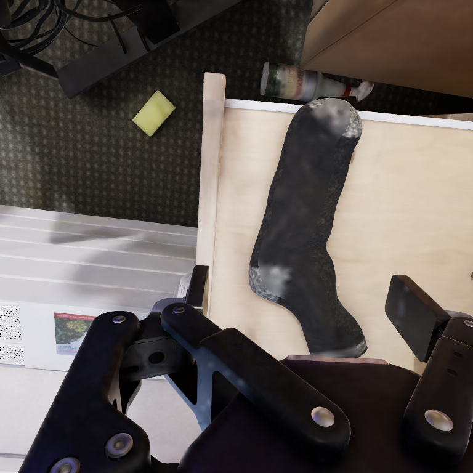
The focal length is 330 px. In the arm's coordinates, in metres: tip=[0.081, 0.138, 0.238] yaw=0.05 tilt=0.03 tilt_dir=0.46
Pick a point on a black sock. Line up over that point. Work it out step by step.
Black sock: at (284, 242)
Where the gripper would land: (258, 194)
Offset right in the picture ≈ 0.029 m
Offset up in the picture ≈ -0.045 m
Picture right, in the arm's axes = (cos(yaw), sin(yaw)) = (cos(0.05), sin(0.05)) = (0.999, 0.050)
Picture up, in the arm's axes = (-sin(yaw), cos(yaw)) = (-0.050, 0.999)
Move = offset right · picture right + offset up · picture up = 0.029 · (0.999, 0.050) + (-0.045) · (-0.050, 0.999) = (0.031, -0.044) m
New position = tip + move = (0.081, 0.138) + (0.031, -0.044) = (0.112, 0.094) m
Distance to move = √(0.031² + (-0.044)²) = 0.054 m
Lined up to begin with (within 0.02 m)? 0.054 ≥ 0.02, so no
